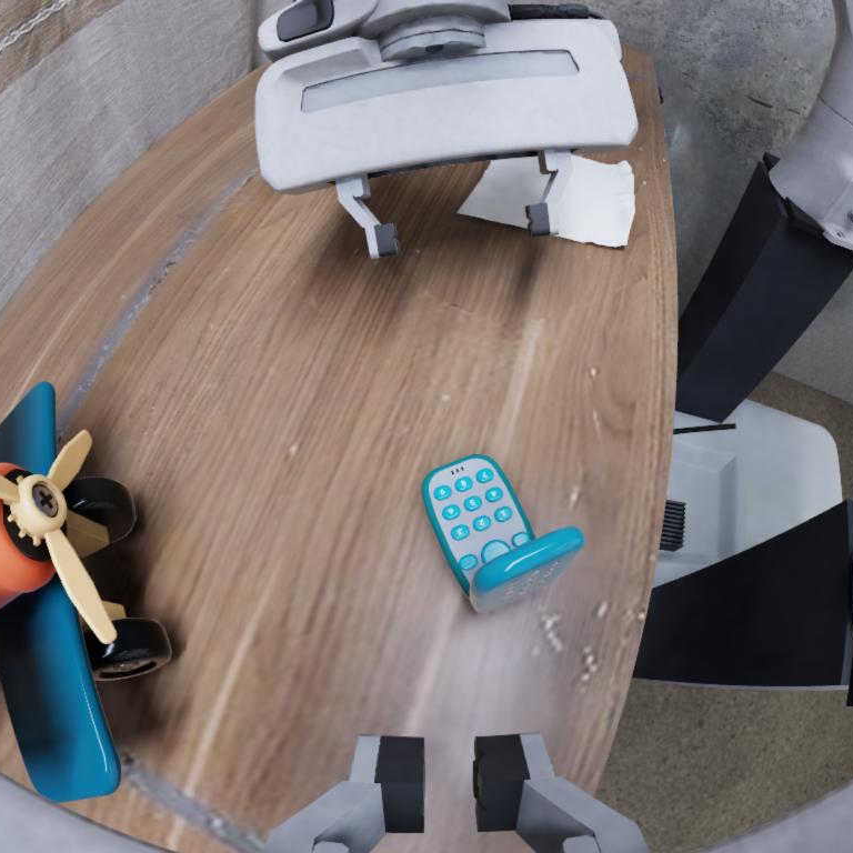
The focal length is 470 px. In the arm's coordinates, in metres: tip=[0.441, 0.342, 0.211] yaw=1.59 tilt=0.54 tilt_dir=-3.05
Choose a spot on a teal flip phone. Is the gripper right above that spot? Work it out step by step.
Teal flip phone: pixel (485, 540)
Where the gripper would land: (451, 693)
Offset right in the picture ≈ 0.019 m
Offset up in the picture ≈ 0.084 m
Picture right, in the arm's axes = (cos(yaw), sin(yaw)) = (cos(1.59), sin(1.59)) = (-0.019, 1.000)
Picture up, in the arm's axes = (-sin(yaw), cos(yaw)) = (-1.000, -0.019)
Move = offset right × picture right + offset up × picture up = 0.019 × (-0.019, 1.000) + 0.084 × (-1.000, -0.019) = (-0.084, 0.017) m
New position = tip + move = (0.441, 0.342) + (-0.084, 0.017) = (0.357, 0.359) m
Length of the move = √((-0.084)² + 0.017²) = 0.086 m
Lined up (within 0.02 m)? 0.086 ≥ 0.02, so no
